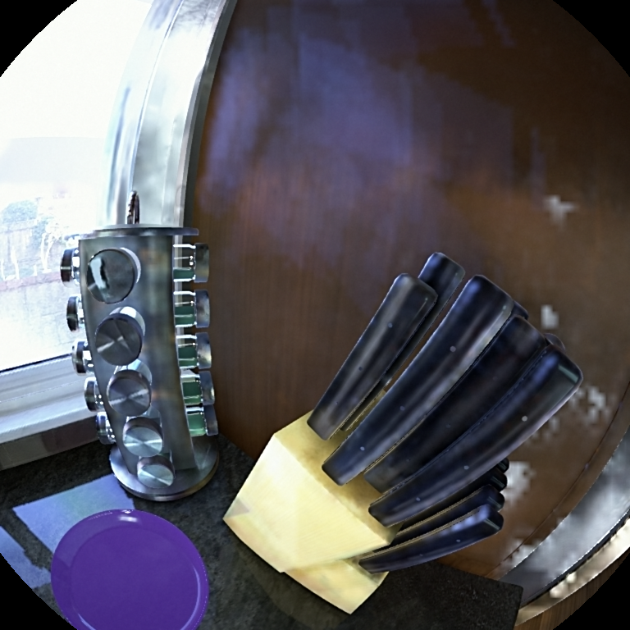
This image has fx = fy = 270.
Report the depth value at the purple plate at [155, 576]. Tell me briefly.
Somewhere near 0.154 meters.
Next, the distance between the spot at [398, 528] and the knife at [470, 522]. Answer in a sentence.
It comes to 0.045 meters.
Looking at this photo, is the knife at [470, 522] or the spot at [398, 528] farther from where the picture was taken? Answer in a sentence.
The spot at [398, 528] is farther.
What distance is there between the purple plate at [155, 576] and the spot at [138, 378]? Answer in a sentence.
It's about 0.224 meters.
Depth to the spot at [322, 530], please. Answer in a sentence.
The camera is 0.132 meters from the spot at [322, 530].
depth of the spot at [171, 410]
Answer in a sentence.
Its depth is about 0.274 meters.
How far is the spot at [138, 378] from me, looking through this camera? Tell me briefly.
Depth: 0.210 meters.
